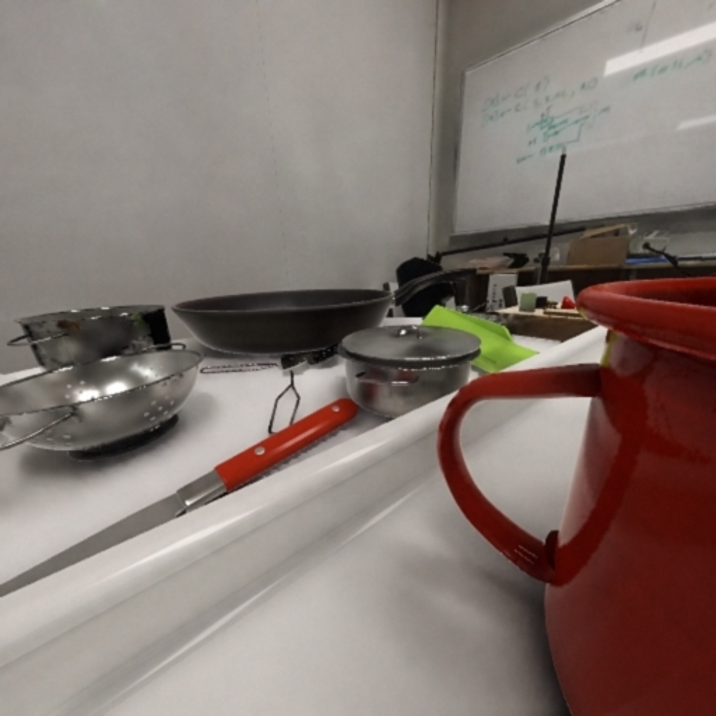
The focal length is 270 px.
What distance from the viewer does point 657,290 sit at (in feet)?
0.200

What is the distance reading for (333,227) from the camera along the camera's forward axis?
1.152 m

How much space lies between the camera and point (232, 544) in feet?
0.228

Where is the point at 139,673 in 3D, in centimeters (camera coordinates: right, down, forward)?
(-4.9, 7.1, 6.1)

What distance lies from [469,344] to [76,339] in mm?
283

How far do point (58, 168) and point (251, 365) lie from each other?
0.665 metres

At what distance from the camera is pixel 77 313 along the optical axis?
254mm

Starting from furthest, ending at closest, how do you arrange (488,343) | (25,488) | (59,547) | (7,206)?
1. (7,206)
2. (488,343)
3. (25,488)
4. (59,547)

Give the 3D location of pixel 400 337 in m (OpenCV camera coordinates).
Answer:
(0.032, -0.015, 0.203)

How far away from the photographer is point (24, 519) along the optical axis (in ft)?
0.357

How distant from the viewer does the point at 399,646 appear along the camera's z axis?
0.210ft

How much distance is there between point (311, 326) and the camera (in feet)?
0.937

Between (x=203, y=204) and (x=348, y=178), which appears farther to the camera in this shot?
(x=348, y=178)

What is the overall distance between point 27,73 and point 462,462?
36.46 inches

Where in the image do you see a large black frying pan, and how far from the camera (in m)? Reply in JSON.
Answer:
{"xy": [267, 336], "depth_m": 0.284}

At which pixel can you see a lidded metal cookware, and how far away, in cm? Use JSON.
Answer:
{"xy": [452, 347], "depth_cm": 17.2}

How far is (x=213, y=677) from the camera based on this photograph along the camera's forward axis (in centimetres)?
6.0

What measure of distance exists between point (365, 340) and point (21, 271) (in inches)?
29.11

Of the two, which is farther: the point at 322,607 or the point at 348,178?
the point at 348,178

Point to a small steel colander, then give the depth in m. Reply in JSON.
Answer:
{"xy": [116, 411], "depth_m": 0.124}
